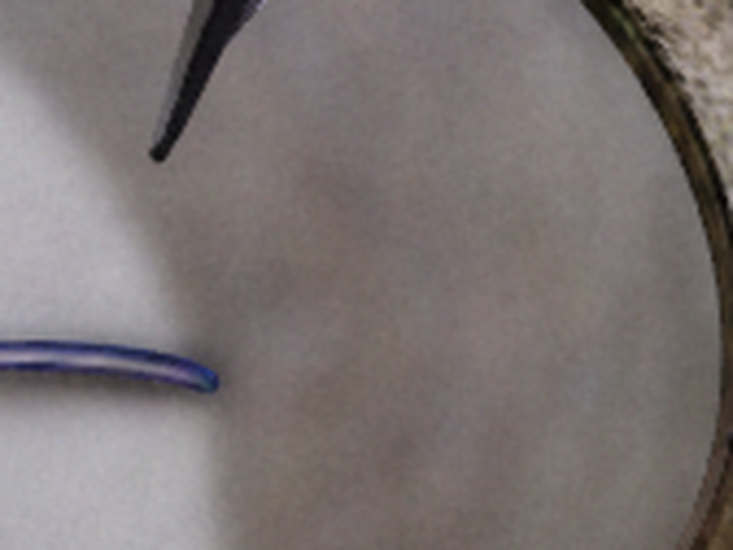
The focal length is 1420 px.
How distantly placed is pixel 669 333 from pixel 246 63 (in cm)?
19.4

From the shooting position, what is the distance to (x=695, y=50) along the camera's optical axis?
48.9 centimetres

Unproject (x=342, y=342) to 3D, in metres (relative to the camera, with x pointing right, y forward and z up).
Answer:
(-0.009, 0.550, -0.025)

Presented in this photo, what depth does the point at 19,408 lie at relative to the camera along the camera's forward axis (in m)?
0.542

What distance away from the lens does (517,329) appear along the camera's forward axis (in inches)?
21.38

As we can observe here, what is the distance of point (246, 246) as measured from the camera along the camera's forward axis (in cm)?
55.5

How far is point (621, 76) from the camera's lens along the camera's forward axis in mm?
514

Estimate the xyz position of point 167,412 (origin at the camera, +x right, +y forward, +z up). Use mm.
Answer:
(-73, 543, -50)

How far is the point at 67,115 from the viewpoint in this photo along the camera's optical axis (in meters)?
0.555

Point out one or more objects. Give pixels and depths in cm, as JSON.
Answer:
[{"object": "dark blue toothbrush", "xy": [89, 355], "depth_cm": 53.0}]

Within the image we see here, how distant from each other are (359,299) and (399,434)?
54 millimetres

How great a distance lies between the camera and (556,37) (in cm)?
52.9

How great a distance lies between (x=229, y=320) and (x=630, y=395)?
15.4 cm

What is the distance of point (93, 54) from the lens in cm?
55.6
